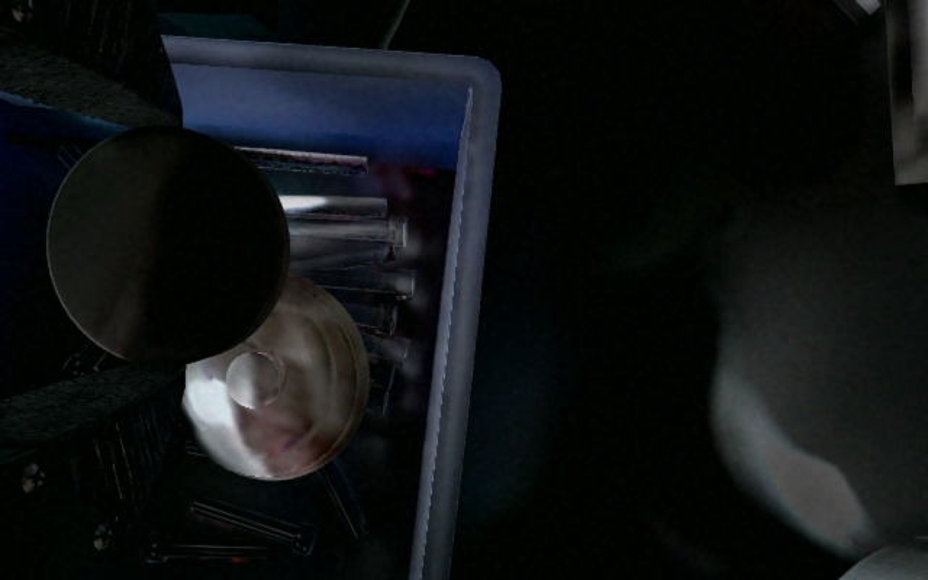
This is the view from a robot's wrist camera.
**What is the remaining forward travel for the fingers to reach the long bolt at (208, 509) (cm)? Round it. Just the number.**
9

